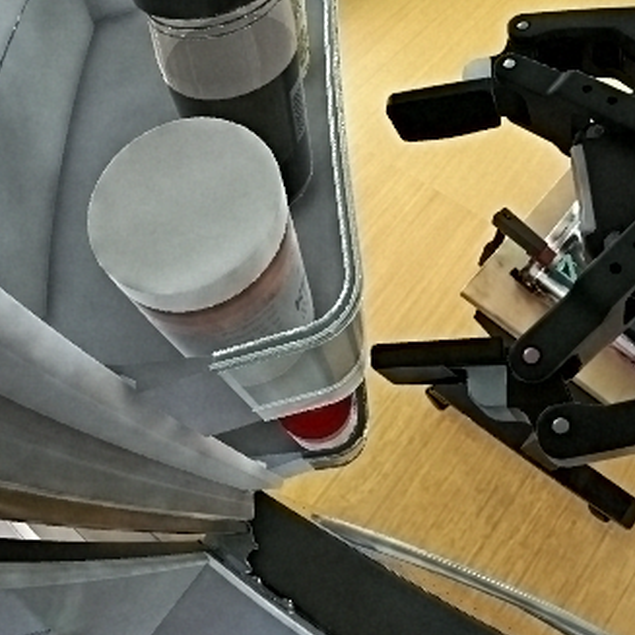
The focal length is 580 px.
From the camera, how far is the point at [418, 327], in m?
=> Close to 1.56 m.
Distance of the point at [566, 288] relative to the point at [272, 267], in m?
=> The distance is about 0.68 m.
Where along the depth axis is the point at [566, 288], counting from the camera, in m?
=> Somewhere near 0.77 m.
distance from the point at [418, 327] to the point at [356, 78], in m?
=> Approximately 0.94 m.
